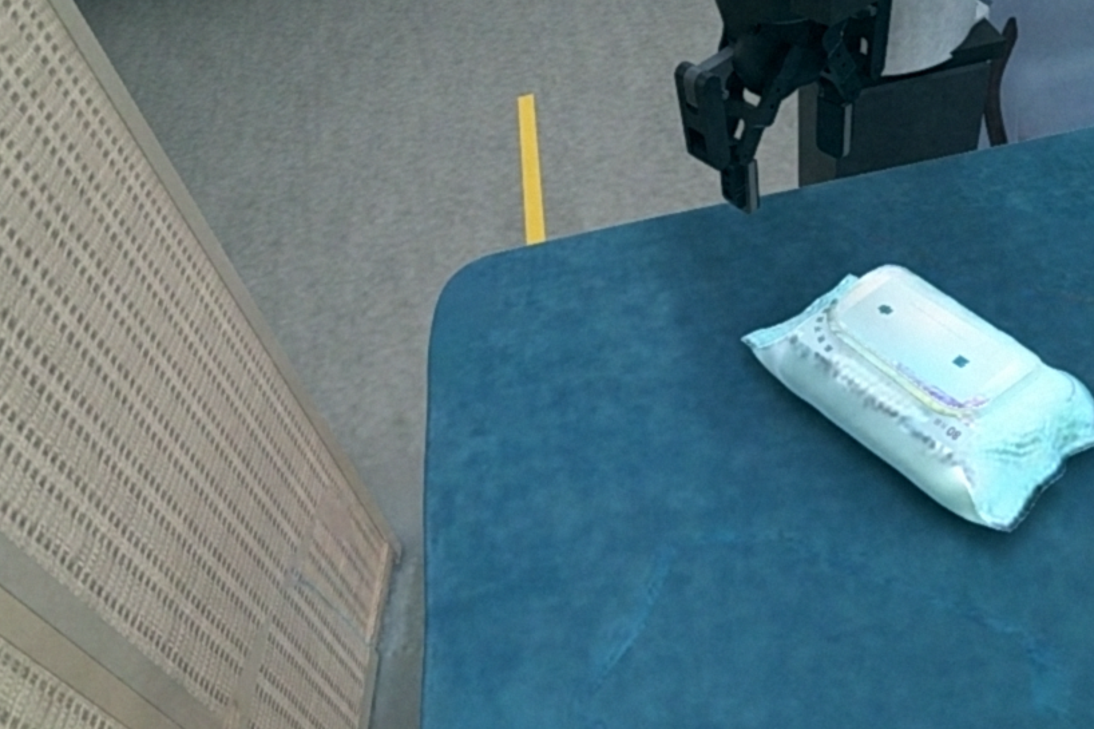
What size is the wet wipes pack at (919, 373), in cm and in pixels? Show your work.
Physical size ≈ 19.0 cm
Endpoints: (819, 297), (1057, 478)
Size in the image = sqrt((1057 - 819)^2 + (478 - 297)^2) = 299 px
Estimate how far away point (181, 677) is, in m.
0.892
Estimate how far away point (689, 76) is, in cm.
46.8
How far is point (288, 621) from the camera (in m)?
1.127
